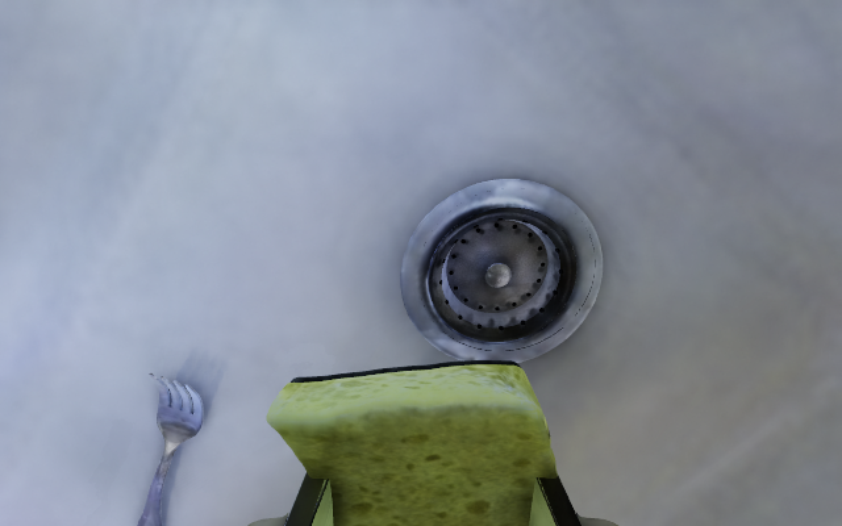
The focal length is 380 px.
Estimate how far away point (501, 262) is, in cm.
22.8
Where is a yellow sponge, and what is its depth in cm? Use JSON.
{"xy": [408, 446], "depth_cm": 9.9}
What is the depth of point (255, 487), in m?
0.265
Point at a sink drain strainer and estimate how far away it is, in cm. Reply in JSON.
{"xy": [522, 258], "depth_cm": 22.7}
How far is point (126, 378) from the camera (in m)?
0.233
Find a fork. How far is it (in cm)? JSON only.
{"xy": [190, 422], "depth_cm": 24.2}
